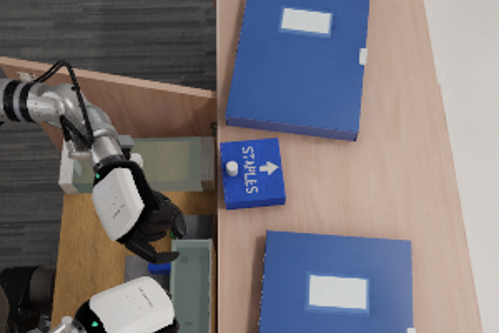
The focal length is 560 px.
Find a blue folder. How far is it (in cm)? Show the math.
Location: (290, 57)
Edge pixels: (236, 50), (363, 65)
Size in pixels = √((363 - 236)² + (65 - 50)²) = 128 px
Real size ≈ 23.3 cm
Depth = focal length · real size / size in pixels = 560 · 23.3 / 128 = 101.9 cm
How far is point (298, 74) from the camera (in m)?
1.012
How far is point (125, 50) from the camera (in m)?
2.134
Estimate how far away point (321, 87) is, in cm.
100.3
